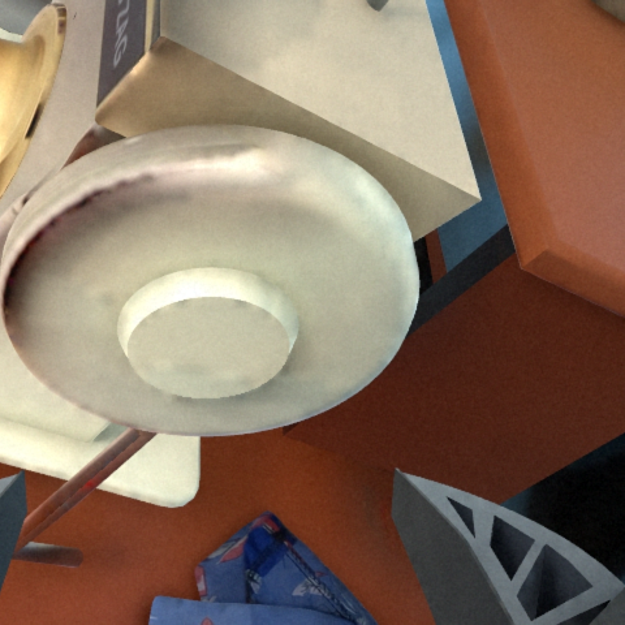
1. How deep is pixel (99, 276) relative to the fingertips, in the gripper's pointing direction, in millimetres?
28
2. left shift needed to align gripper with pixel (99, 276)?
Yes.
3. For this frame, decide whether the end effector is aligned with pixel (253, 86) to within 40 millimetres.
No.
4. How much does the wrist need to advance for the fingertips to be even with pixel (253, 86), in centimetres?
2.2
